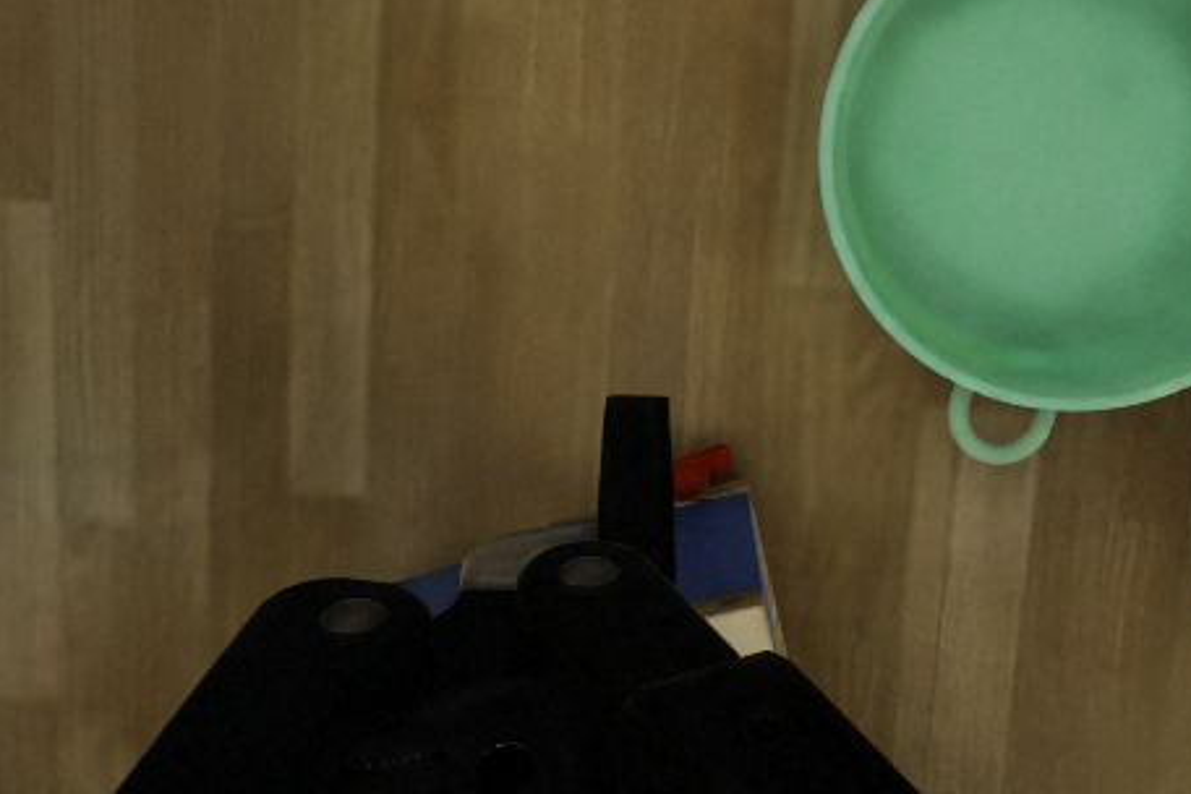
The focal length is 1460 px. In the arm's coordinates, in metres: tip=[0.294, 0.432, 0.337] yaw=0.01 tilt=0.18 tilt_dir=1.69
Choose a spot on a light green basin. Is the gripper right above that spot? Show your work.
Light green basin: at (1079, 202)
Spot straight below the gripper: (770, 209)
Gap right in the picture ≈ 0.101 m
Gap up in the picture ≈ 0.003 m
Picture right, in the arm's axes = (cos(yaw), sin(yaw)) = (cos(0.01), sin(0.01)) = (1.000, 0.010)
Picture up, in the arm's axes = (-sin(yaw), cos(yaw)) = (-0.010, 1.000)
Move = gap right · picture right + gap up · picture up = 0.101 · (1.000, 0.010) + 0.003 · (-0.010, 1.000) = (0.101, 0.004) m
Target = tip + move = (0.294, 0.432) + (0.101, 0.004) = (0.395, 0.436) m
Distance to move = √(0.101² + 0.004²) = 0.101 m
Lined up (within 0.02 m)? 0.101 ≥ 0.02, so no
